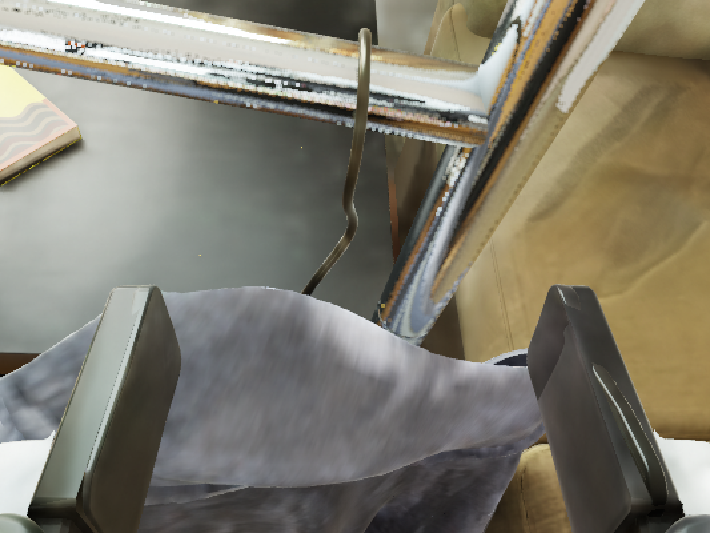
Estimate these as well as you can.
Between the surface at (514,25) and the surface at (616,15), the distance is 0.8 inches.
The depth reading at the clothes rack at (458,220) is 6.9 inches.
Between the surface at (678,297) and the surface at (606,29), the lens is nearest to the surface at (606,29).
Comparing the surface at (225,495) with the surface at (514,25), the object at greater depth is the surface at (225,495).
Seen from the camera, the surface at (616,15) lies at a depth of 4.6 inches.
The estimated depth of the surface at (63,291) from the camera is 21.3 inches.
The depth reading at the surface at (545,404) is 4.0 inches.
